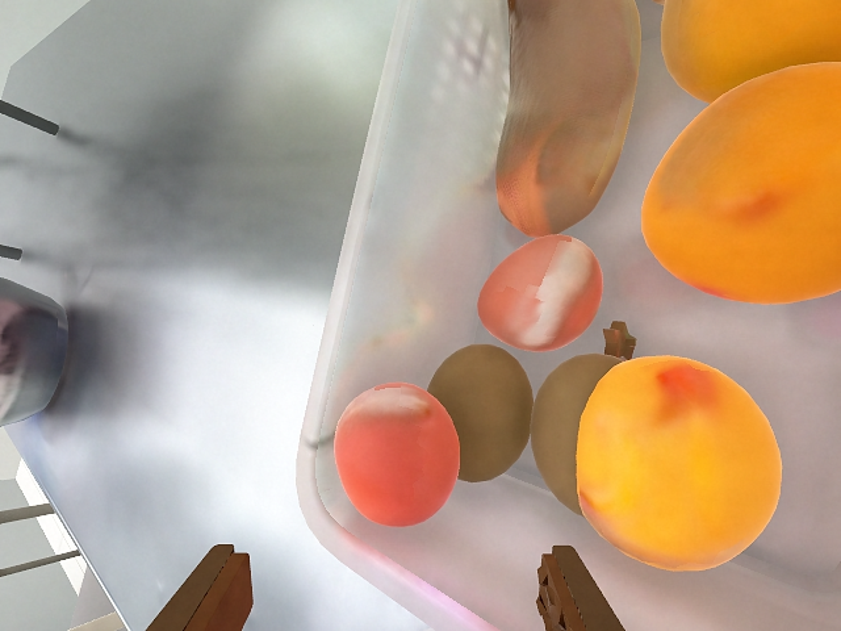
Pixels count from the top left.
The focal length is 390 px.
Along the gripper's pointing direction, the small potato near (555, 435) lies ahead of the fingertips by 52 mm.
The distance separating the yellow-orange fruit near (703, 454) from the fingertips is 81 mm.
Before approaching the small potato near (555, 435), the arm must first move 49 mm right and 3 mm up.
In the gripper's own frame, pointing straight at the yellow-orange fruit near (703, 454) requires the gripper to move up.
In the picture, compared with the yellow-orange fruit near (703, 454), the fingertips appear lower.
